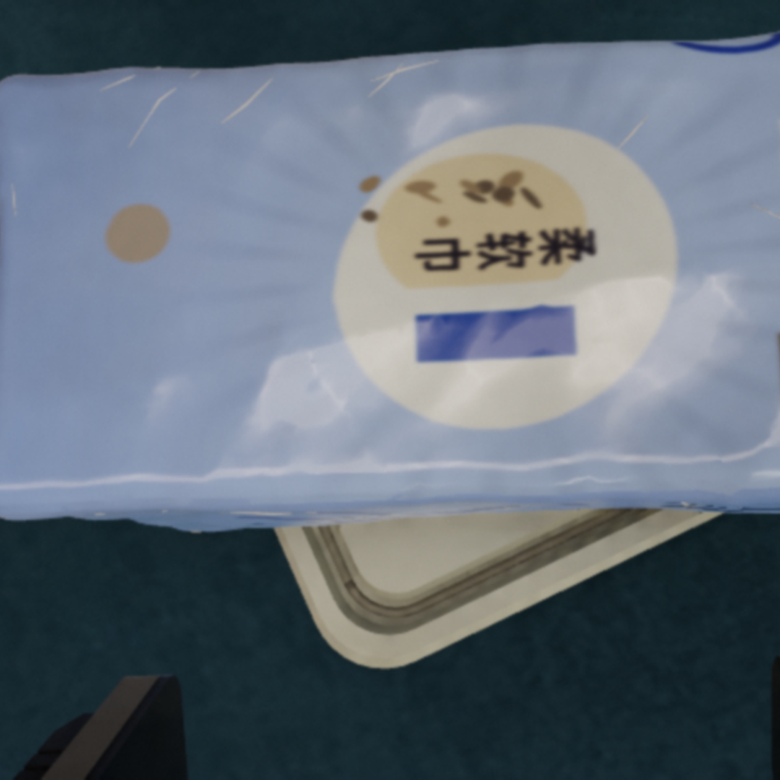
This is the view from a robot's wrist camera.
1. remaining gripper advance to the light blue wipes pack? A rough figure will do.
5 centimetres
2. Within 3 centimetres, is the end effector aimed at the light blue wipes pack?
No
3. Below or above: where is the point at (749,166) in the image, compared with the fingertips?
Above
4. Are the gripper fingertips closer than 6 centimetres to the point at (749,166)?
No
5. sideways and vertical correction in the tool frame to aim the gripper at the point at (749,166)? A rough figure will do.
Right 5 centimetres and up 9 centimetres
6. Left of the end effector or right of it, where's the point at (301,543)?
Left
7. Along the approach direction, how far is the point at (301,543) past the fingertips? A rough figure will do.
16 centimetres
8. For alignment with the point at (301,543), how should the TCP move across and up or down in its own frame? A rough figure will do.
Left 5 centimetres and down 2 centimetres
